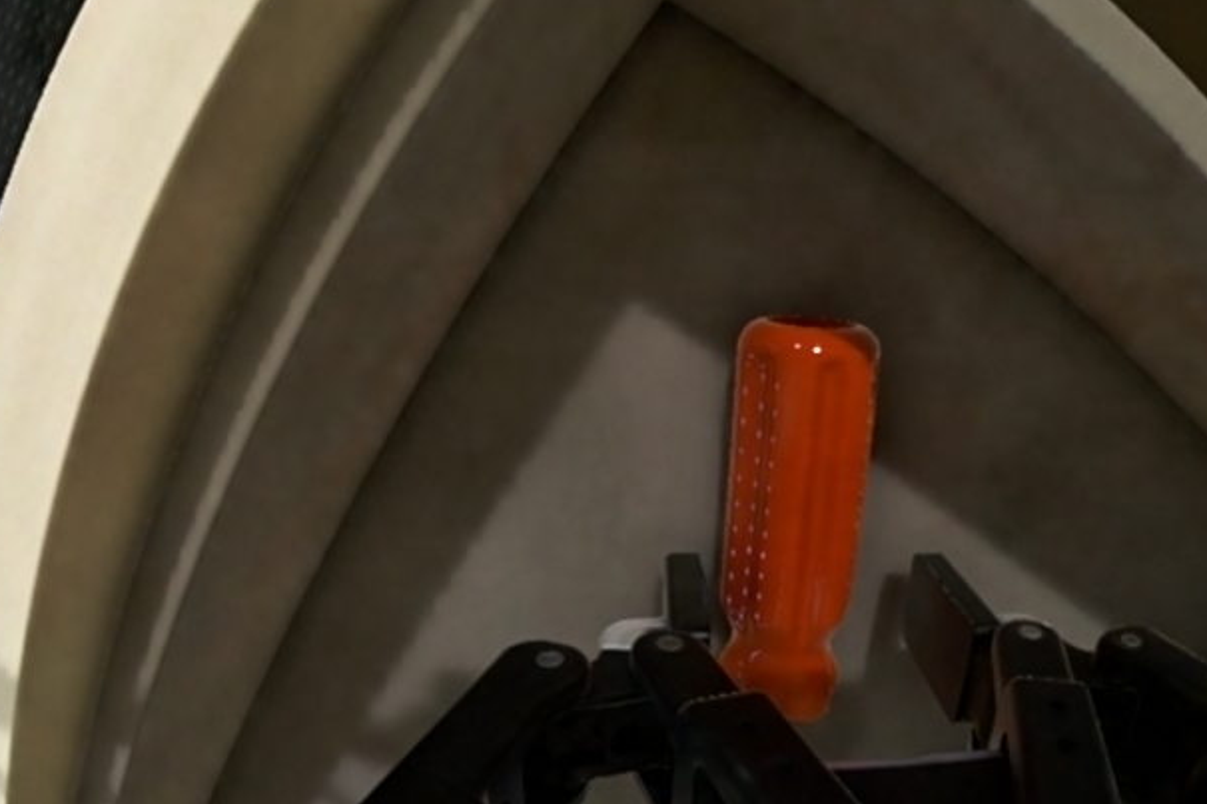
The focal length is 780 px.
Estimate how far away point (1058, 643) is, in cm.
11.1
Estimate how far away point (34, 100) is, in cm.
65.9
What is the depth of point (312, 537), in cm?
15.3
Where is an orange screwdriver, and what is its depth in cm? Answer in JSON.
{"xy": [820, 485], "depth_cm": 14.6}
